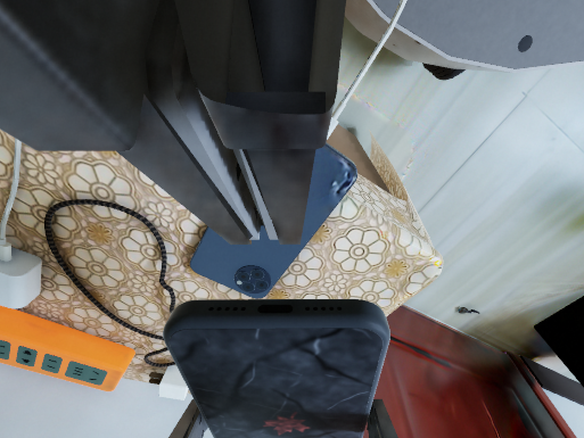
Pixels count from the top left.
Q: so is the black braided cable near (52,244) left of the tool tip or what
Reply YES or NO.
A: YES
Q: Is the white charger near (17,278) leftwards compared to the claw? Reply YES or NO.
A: YES
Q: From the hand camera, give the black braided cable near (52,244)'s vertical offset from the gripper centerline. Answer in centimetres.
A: up: 5.6 centimeters
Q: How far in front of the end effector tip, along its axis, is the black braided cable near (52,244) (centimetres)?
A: 11.1 centimeters
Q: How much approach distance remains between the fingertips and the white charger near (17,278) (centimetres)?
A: 9.6 centimeters
